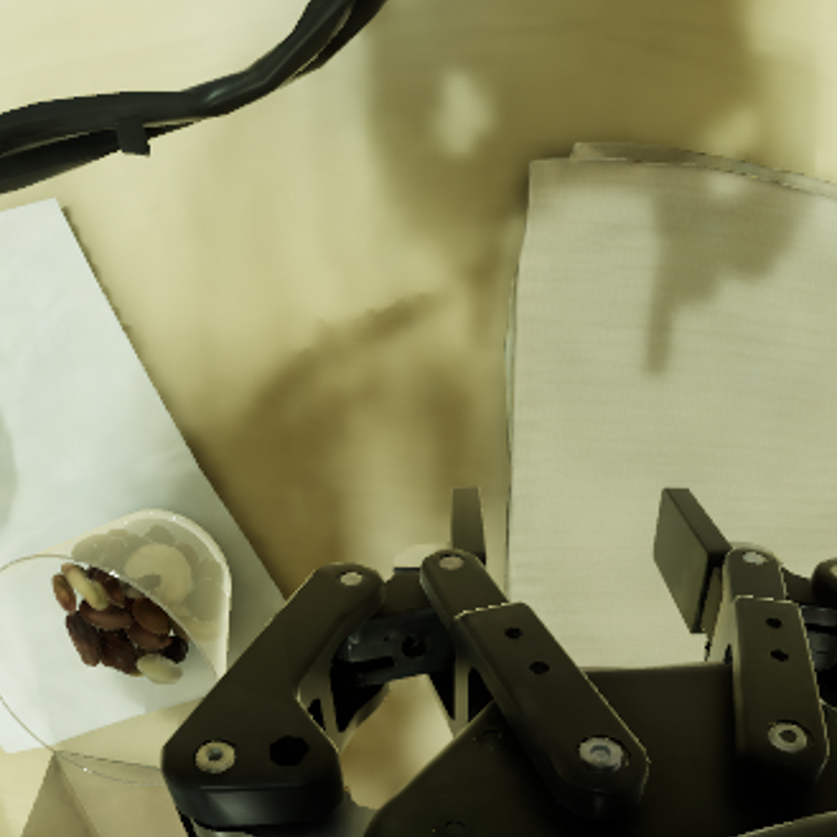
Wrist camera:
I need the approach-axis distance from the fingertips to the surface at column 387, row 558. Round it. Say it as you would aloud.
five centimetres

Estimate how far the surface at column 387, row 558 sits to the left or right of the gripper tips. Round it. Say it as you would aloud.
left five centimetres

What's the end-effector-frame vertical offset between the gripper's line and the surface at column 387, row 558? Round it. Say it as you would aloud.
down four centimetres

